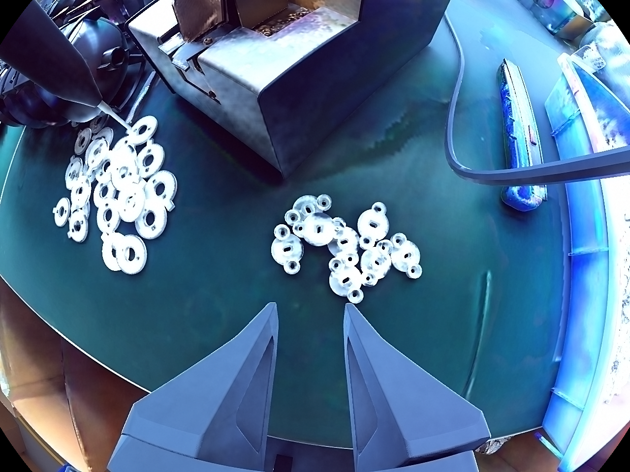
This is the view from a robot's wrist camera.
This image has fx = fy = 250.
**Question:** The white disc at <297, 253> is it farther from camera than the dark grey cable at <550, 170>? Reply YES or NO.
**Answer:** YES

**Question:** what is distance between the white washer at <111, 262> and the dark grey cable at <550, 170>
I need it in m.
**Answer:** 0.22

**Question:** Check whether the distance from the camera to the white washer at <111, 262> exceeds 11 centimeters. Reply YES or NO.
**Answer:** YES

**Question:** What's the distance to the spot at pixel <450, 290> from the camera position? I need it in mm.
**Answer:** 142

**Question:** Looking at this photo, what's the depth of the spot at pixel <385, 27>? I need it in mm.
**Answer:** 92

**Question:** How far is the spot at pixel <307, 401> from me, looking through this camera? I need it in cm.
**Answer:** 13

